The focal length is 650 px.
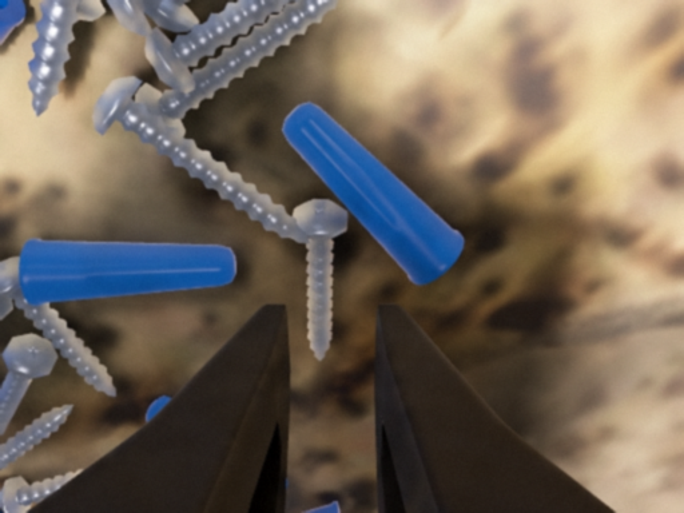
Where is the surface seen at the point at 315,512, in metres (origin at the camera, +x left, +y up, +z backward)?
(0.005, -0.048, -0.123)

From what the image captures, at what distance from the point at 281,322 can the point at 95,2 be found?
0.136ft

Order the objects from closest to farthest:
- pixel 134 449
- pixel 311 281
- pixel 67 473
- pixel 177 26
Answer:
pixel 134 449, pixel 177 26, pixel 311 281, pixel 67 473

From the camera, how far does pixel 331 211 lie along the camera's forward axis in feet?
0.280

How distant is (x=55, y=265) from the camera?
8.8 centimetres

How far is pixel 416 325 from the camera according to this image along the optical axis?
0.240 feet

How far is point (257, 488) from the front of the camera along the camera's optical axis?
0.237 feet

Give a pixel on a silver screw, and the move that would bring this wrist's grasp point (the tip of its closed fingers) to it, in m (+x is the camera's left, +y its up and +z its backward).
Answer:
[319,270], offset (0.002, 0.009, -0.005)

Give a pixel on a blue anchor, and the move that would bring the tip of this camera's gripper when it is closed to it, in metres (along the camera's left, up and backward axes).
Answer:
(327,152), offset (0.000, 0.024, 0.006)

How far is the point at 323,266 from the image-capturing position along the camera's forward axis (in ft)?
0.296

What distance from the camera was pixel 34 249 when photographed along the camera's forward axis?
0.089m

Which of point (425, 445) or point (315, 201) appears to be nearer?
point (425, 445)

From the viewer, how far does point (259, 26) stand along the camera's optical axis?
2.97 inches

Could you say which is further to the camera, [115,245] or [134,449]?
[115,245]

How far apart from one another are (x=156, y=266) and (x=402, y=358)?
0.041m

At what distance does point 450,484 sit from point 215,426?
0.018 metres

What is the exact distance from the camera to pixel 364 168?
0.081 m

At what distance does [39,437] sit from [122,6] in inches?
3.11

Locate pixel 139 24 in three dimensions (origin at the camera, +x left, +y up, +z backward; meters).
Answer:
(0.020, 0.023, -0.066)
